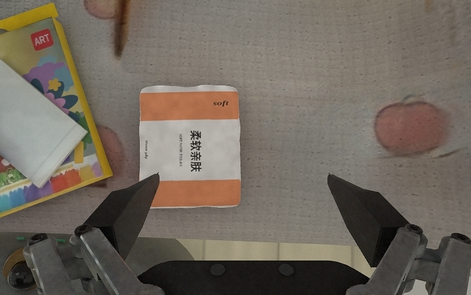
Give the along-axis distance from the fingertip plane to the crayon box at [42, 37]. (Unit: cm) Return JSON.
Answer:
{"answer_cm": 12.0}
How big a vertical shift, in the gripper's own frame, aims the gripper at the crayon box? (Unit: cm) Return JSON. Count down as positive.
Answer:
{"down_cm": -8.6}
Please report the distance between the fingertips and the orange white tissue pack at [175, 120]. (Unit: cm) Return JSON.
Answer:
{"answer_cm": 8.4}
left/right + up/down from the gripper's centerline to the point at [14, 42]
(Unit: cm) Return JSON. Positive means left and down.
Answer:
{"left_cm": 22.4, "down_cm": -8.2}
